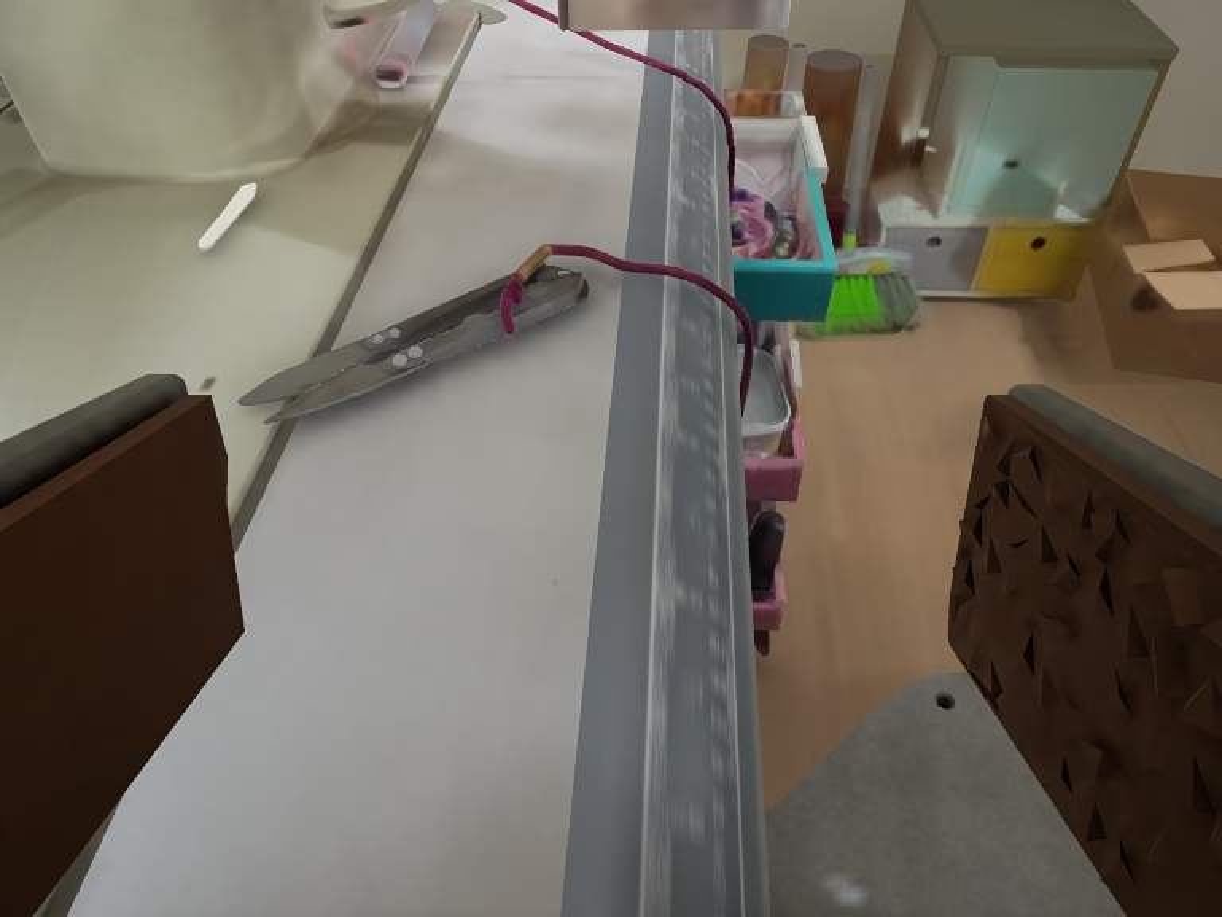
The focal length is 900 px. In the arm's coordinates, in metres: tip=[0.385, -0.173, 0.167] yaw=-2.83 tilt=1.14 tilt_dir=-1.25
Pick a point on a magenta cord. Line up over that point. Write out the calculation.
Magenta cord: pixel (621, 266)
Where the gripper would land: (606, 891)
Offset right in the image ≈ 0.002 m
Offset up in the image ≈ 0.181 m
Image right, in the arm's axes = (cos(yaw), sin(yaw)) = (cos(-2.83), sin(-2.83)) = (-0.952, -0.307)
Image up, in the arm's axes = (-sin(yaw), cos(yaw)) = (0.307, -0.952)
Move = offset right × image right + offset up × image up = 0.002 × (-0.952, -0.307) + 0.181 × (0.307, -0.952) = (0.054, -0.173) m
Goal = tip + move = (0.385, -0.173) + (0.054, -0.173) = (0.439, -0.346) m
Distance to move = √(0.054² + (-0.173)²) = 0.181 m
Already lined up (within 0.02 m)? 0.181 ≥ 0.02, so no
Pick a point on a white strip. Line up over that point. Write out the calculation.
White strip: pixel (212, 236)
Where the gripper would land: (606, 891)
Offset right in the image ≈ -0.131 m
Offset up in the image ≈ 0.201 m
Image right, in the arm's axes = (cos(yaw), sin(yaw)) = (cos(-2.83), sin(-2.83)) = (-0.952, -0.307)
Image up, in the arm's axes = (-sin(yaw), cos(yaw)) = (0.307, -0.952)
Move = offset right × image right + offset up × image up = -0.131 × (-0.952, -0.307) + 0.201 × (0.307, -0.952) = (0.186, -0.151) m
Goal = tip + move = (0.385, -0.173) + (0.186, -0.151) = (0.571, -0.324) m
Distance to move = √(0.186² + (-0.151)²) = 0.240 m
Already lined up (within 0.02 m)? 0.240 ≥ 0.02, so no
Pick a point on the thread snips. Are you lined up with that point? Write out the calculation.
Thread snips: pixel (552, 292)
Where the gripper would land: (606, 891)
Offset right in the image ≈ -0.018 m
Offset up in the image ≈ 0.166 m
Image right, in the arm's axes = (cos(yaw), sin(yaw)) = (cos(-2.83), sin(-2.83)) = (-0.952, -0.307)
Image up, in the arm's axes = (-sin(yaw), cos(yaw)) = (0.307, -0.952)
Move = offset right × image right + offset up × image up = -0.018 × (-0.952, -0.307) + 0.166 × (0.307, -0.952) = (0.068, -0.153) m
Goal = tip + move = (0.385, -0.173) + (0.068, -0.153) = (0.453, -0.326) m
Distance to move = √(0.068² + (-0.153)²) = 0.167 m
Lined up (within 0.02 m)? 0.167 ≥ 0.02, so no
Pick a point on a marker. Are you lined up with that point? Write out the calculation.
Marker: pixel (387, 67)
Where the gripper would land: (606, 891)
Offset right in the image ≈ -0.095 m
Offset up in the image ≈ 0.323 m
Image right, in the arm's axes = (cos(yaw), sin(yaw)) = (cos(-2.83), sin(-2.83)) = (-0.952, -0.307)
Image up, in the arm's axes = (-sin(yaw), cos(yaw)) = (0.307, -0.952)
Move = offset right × image right + offset up × image up = -0.095 × (-0.952, -0.307) + 0.323 × (0.307, -0.952) = (0.190, -0.278) m
Goal = tip + move = (0.385, -0.173) + (0.190, -0.278) = (0.575, -0.451) m
Distance to move = √(0.190² + (-0.278)²) = 0.337 m
Lined up (within 0.02 m)? 0.337 ≥ 0.02, so no
